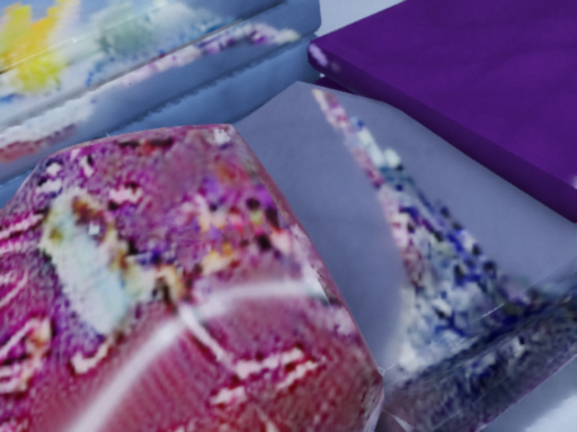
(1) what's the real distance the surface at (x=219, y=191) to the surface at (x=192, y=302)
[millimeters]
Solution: Just about 98mm.
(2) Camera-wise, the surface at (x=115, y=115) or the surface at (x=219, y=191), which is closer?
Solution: It looks like the surface at (x=219, y=191) is nearer.
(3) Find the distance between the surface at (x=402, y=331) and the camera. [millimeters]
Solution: About 504mm.
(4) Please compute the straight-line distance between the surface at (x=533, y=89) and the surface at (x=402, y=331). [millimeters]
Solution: It's about 274mm.
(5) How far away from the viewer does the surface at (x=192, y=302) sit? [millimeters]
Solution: Close to 401mm.
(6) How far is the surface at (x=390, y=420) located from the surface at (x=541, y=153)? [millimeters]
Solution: It comes to 251mm.
